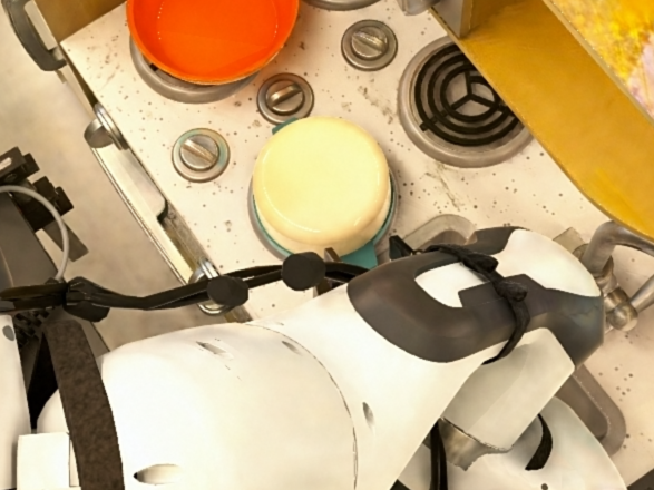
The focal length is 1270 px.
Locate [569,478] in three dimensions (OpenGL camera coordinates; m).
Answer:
(0.143, -0.138, -0.758)

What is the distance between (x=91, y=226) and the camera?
1.755 m

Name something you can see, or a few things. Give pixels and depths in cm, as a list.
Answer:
- orange bowl [189,7]: 119.1 cm

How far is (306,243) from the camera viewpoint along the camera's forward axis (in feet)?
3.505

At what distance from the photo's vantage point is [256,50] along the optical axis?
3.852 ft

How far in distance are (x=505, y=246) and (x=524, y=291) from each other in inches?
3.30

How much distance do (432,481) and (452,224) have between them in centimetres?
43.3

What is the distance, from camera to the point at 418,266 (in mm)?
618

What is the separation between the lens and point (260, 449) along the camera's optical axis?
0.460 metres

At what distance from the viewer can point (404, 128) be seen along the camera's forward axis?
1.161m

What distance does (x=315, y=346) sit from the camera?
1.788ft

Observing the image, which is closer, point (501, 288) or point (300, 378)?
point (300, 378)

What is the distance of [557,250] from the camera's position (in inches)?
29.35

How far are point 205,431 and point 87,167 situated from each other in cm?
138.1

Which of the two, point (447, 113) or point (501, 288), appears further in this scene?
point (447, 113)

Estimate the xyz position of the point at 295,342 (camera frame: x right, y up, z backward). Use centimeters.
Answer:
(-1.3, -4.1, -53.5)

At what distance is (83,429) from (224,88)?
760 millimetres
